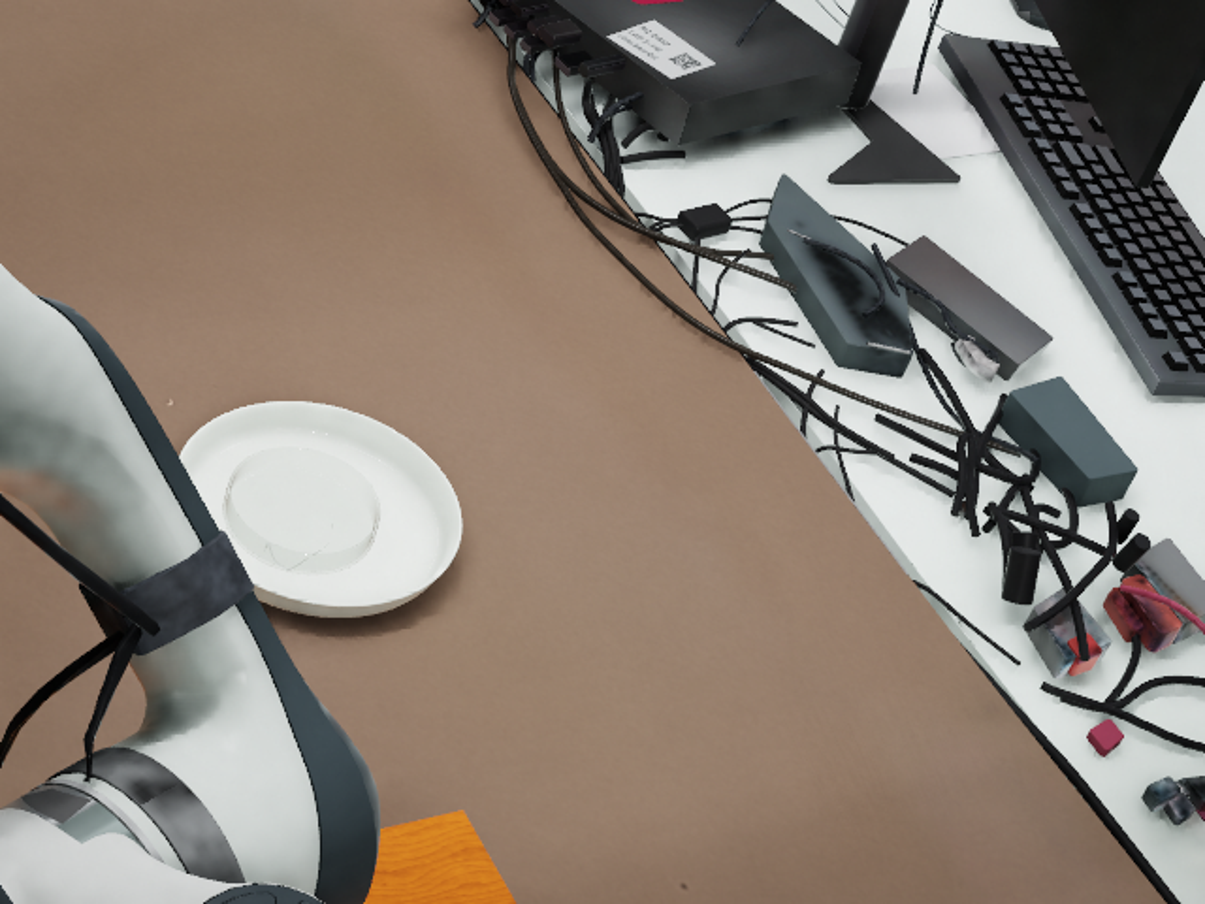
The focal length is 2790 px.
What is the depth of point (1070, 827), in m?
1.761
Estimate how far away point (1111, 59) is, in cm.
213.9
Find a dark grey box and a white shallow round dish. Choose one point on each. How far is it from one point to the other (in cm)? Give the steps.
Dark grey box: at (1068, 441), depth ≈ 201.7 cm
White shallow round dish: at (281, 524), depth ≈ 176.0 cm
Difference in the image plane ≈ 54.1 cm
Depth difference = 201.7 − 176.0 = 25.7 cm
Distance = √(difference in the image plane² + depth difference²) = √(54.1² + 25.7²) = 59.9 cm
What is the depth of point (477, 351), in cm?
195.0
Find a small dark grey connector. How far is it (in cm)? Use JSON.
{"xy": [1181, 790], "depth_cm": 181.3}
